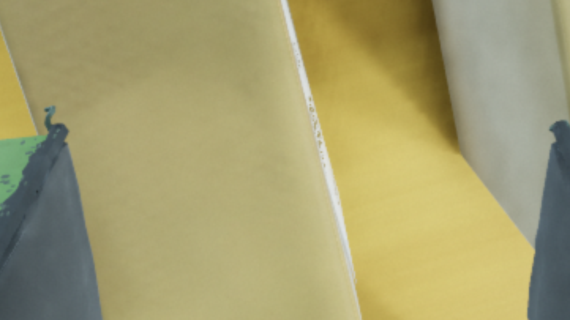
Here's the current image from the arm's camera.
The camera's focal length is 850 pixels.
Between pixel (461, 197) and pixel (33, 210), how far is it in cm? 19.3 cm
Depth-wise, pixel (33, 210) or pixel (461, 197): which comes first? pixel (33, 210)
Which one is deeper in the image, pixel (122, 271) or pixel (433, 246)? pixel (433, 246)
